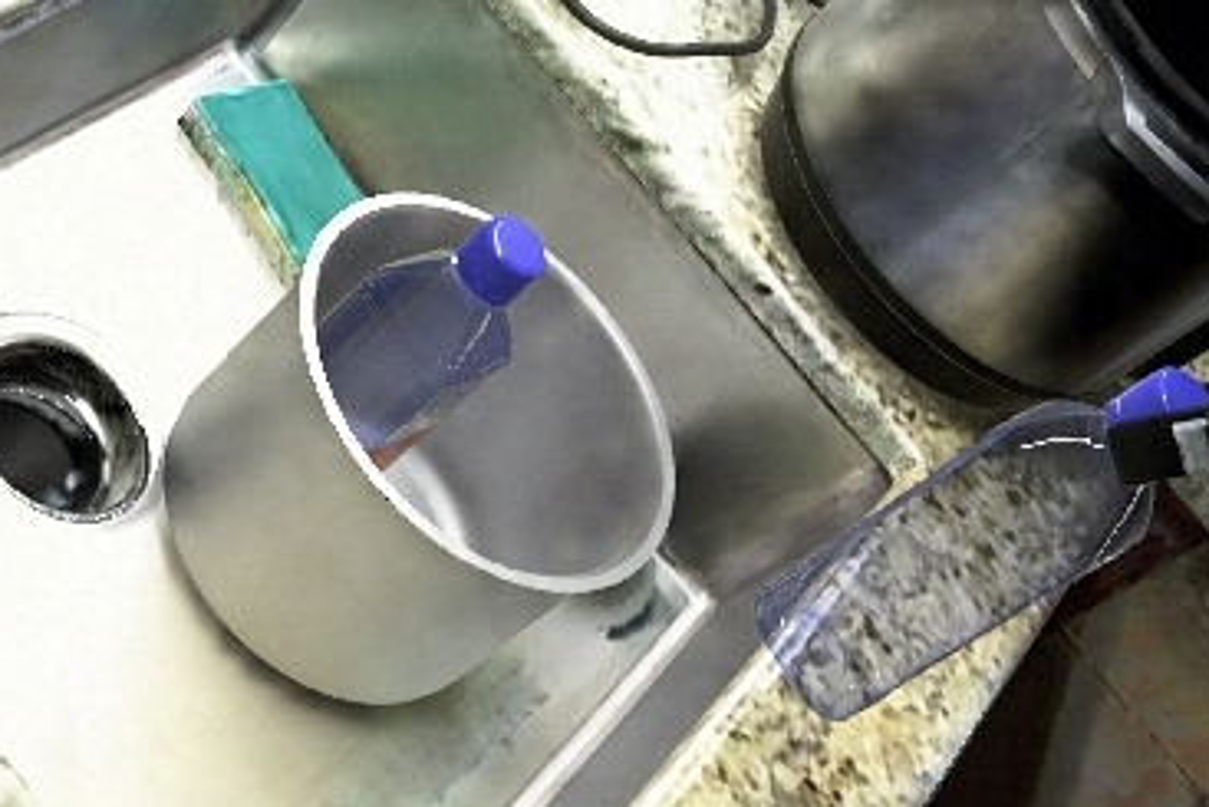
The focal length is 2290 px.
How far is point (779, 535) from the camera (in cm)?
115.8
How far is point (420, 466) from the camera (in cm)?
111.5
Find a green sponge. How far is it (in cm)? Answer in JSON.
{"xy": [281, 205], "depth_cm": 112.6}
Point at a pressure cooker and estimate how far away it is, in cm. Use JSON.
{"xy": [1184, 107], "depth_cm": 98.1}
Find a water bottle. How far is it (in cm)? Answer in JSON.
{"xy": [1009, 522], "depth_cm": 79.0}
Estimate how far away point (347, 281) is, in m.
1.03
